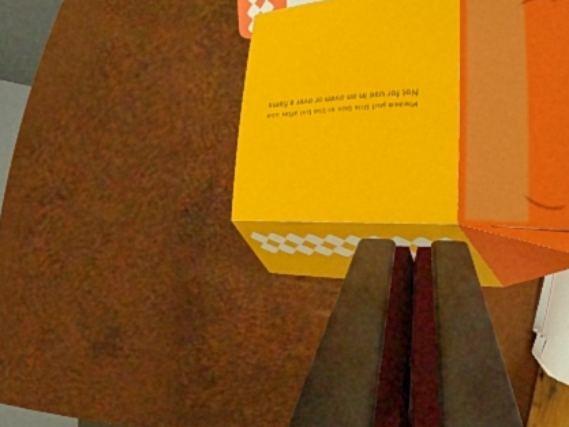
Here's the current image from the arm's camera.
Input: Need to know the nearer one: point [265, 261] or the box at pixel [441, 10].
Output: I'd say the box at pixel [441, 10].
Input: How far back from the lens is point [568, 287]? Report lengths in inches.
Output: The depth is 16.4 inches.
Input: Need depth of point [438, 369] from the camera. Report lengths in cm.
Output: Around 4.0 centimeters.
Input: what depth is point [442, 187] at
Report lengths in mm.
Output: I'd say 149 millimeters.
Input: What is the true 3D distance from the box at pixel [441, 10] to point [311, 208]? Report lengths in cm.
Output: approx 8.4 centimeters
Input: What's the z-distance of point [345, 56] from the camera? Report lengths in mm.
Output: I'd estimate 175 millimeters.
